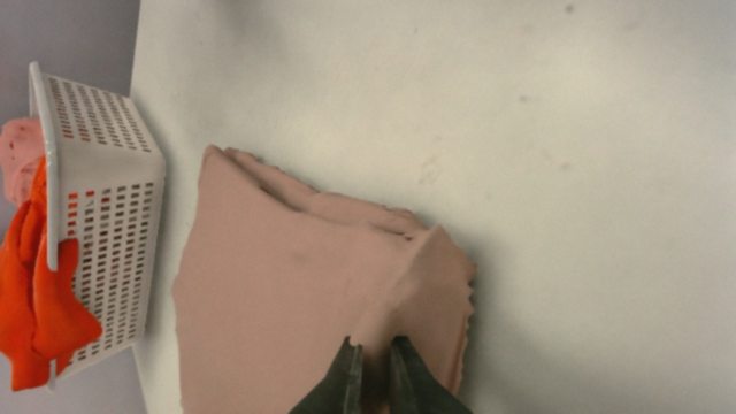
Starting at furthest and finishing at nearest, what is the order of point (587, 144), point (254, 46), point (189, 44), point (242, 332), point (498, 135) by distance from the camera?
1. point (189, 44)
2. point (254, 46)
3. point (242, 332)
4. point (498, 135)
5. point (587, 144)

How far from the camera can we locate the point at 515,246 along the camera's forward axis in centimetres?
14.0

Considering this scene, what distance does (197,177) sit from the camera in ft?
1.23

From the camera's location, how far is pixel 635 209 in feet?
0.37

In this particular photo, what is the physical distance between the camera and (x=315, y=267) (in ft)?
0.51

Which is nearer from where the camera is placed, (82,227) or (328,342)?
(328,342)

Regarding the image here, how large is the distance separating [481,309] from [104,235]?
420mm

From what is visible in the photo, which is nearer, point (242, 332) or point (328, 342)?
point (328, 342)

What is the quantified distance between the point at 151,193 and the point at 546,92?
0.43 m

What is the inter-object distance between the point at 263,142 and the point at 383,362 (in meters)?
0.20

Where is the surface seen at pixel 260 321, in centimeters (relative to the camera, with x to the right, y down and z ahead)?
(-5.1, 5.5, 18.7)

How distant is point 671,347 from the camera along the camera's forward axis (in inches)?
4.26

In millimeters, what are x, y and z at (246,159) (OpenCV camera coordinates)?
(-82, -32, 265)

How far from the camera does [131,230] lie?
441mm

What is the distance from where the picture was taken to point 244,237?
216 mm

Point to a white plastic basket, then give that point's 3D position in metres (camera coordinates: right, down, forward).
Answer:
(127, 167), at (-0.246, -0.041, 0.400)

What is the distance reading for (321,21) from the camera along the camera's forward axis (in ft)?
0.72

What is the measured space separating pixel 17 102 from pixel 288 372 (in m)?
0.63
